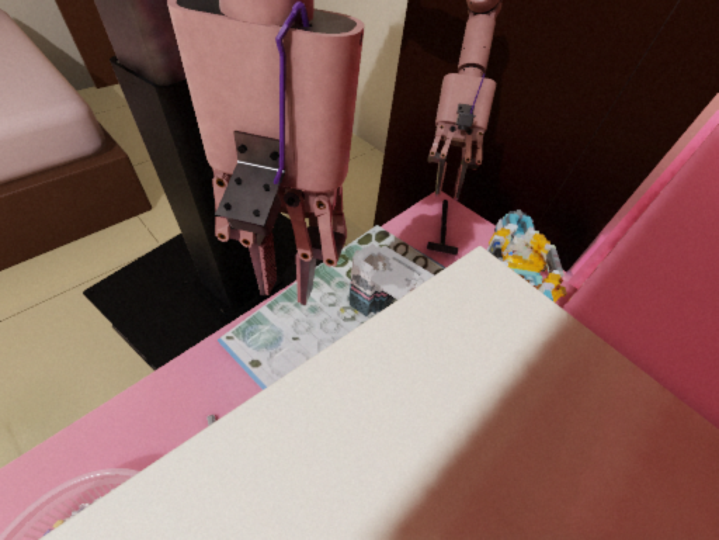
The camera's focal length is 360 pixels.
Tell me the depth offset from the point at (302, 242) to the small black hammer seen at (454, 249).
14.0 inches
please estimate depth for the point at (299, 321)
19.8 inches
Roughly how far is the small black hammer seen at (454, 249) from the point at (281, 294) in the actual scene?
11.4 inches
